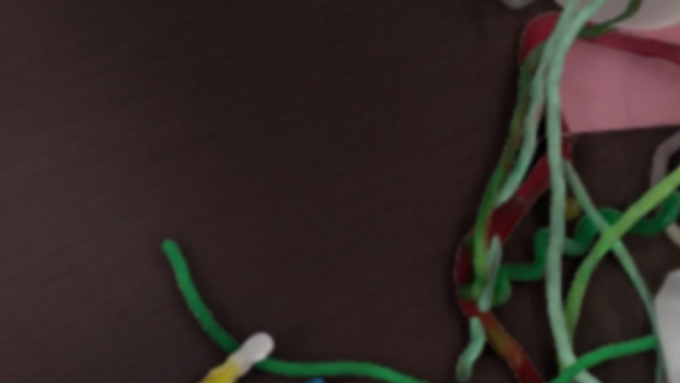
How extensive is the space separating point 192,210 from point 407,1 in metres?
0.168

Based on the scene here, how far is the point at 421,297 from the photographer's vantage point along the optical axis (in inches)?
26.20

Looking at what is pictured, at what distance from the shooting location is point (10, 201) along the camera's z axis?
0.661 metres

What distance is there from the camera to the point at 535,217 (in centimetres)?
69.1

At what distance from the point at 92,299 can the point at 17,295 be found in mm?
34

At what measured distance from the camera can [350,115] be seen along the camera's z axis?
702 millimetres

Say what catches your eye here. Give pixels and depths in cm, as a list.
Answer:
- long dark green strand [480,226]: 66.0 cm

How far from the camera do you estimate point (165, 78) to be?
2.292 feet

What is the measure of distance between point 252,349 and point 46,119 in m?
0.161

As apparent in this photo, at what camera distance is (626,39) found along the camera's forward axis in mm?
730

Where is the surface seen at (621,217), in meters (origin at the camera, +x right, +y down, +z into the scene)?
(0.139, 0.013, 0.666)

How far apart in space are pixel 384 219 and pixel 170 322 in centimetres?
11.8

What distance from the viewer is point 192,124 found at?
69.0cm

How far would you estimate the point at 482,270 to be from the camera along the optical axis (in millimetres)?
653

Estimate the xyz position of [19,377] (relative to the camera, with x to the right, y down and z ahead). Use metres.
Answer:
(-0.146, 0.085, 0.627)
